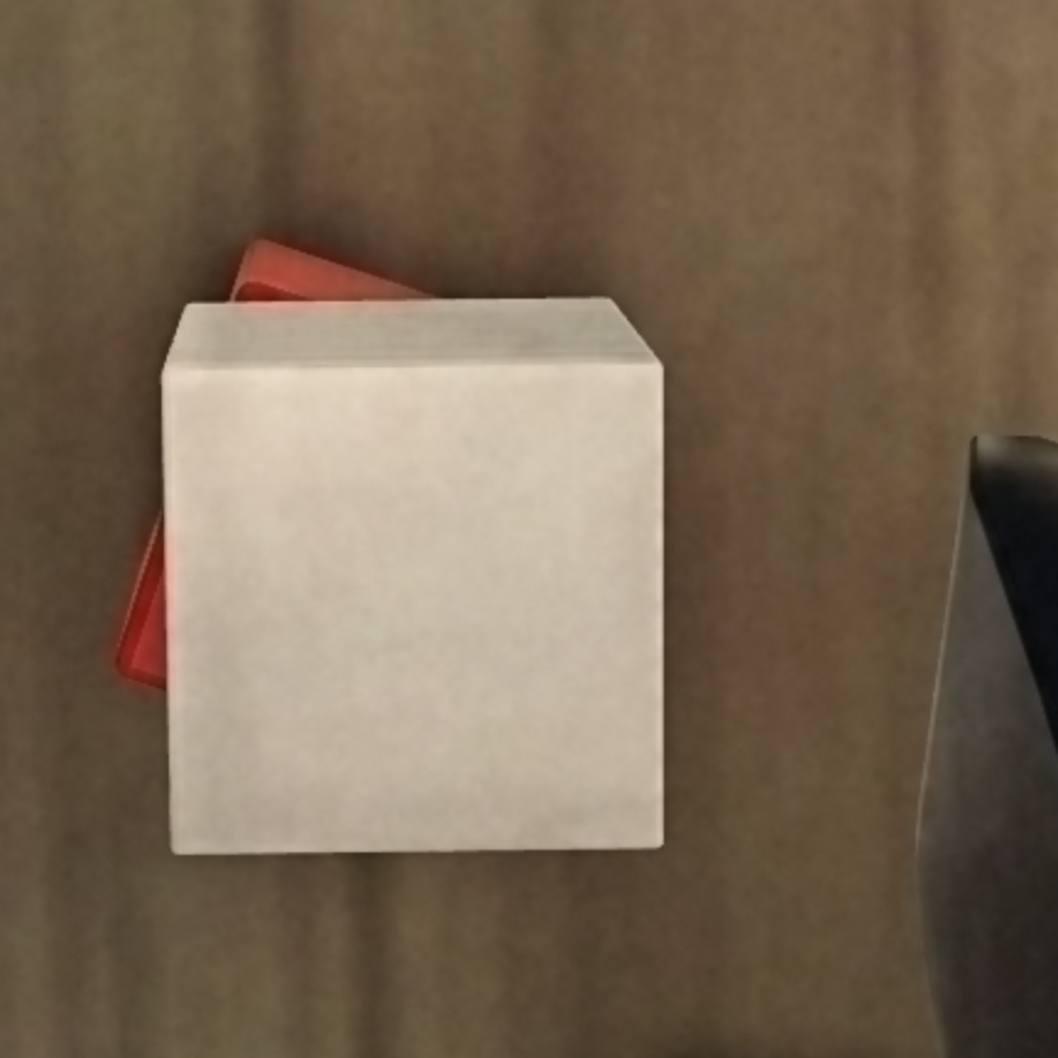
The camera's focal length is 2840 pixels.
Query: Tell me how wide the pale cube at pixel x=405, y=601 is.
Result: ~28 mm
Query: Please report the distance between the lens and the pale cube at pixel x=405, y=601.
Result: ~162 mm
